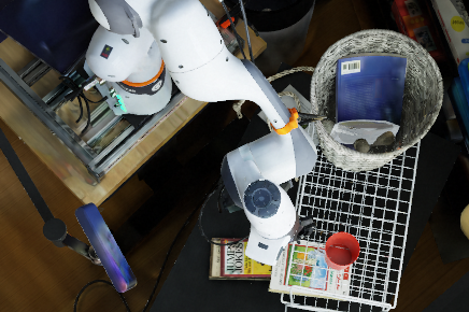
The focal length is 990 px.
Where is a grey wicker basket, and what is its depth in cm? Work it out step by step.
Position in the image: (417, 110)
Edges: (316, 132), (431, 56)
Span in pixels = √((431 − 316)² + (132 − 56)²) = 138 px
Physical span ≈ 28.7 cm
Distance = focal length × physical span / span in pixels = 990 × 28.7 / 138 = 205.9 cm
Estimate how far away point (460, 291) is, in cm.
53.0
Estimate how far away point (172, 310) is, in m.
2.560
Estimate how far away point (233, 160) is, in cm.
184.6
